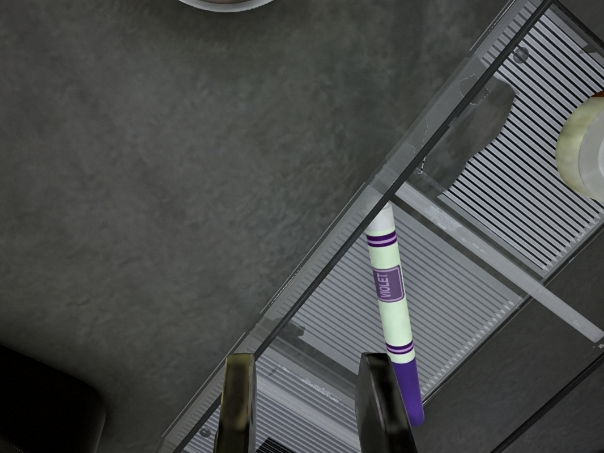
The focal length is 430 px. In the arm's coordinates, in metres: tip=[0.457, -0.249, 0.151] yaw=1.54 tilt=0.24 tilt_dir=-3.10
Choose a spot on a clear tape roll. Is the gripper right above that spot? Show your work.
Clear tape roll: pixel (591, 128)
Where the gripper would land: (294, 230)
Error right in the image ≈ 0.129 m
Error up in the image ≈ 0.057 m
Image right, in the arm's axes = (cos(yaw), sin(yaw)) = (cos(1.54), sin(1.54)) = (0.031, 1.000)
Image up, in the arm's axes = (-sin(yaw), cos(yaw)) = (-1.000, 0.031)
Move = error right × image right + error up × image up = 0.129 × (0.031, 1.000) + 0.057 × (-1.000, 0.031) = (-0.053, 0.131) m
New position = tip + move = (0.457, -0.249) + (-0.053, 0.131) = (0.404, -0.118) m
Distance to move = √((-0.053)² + 0.131²) = 0.141 m
Lined up (within 0.02 m)? 0.141 ≥ 0.02, so no
